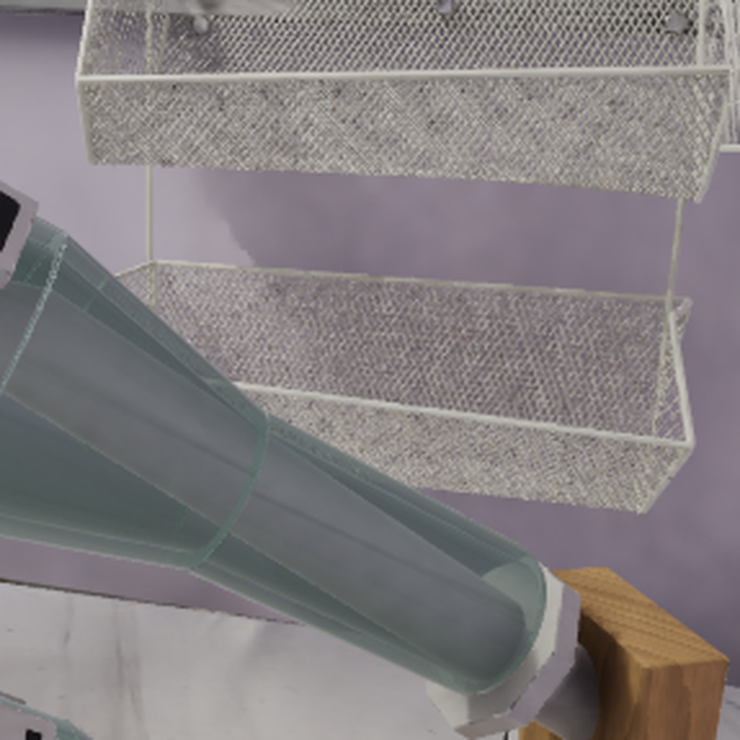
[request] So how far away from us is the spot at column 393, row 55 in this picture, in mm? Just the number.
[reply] 646
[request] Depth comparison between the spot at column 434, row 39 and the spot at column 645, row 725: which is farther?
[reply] spot at column 434, row 39
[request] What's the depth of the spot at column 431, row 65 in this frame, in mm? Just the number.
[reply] 642
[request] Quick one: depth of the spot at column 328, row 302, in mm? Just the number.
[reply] 682
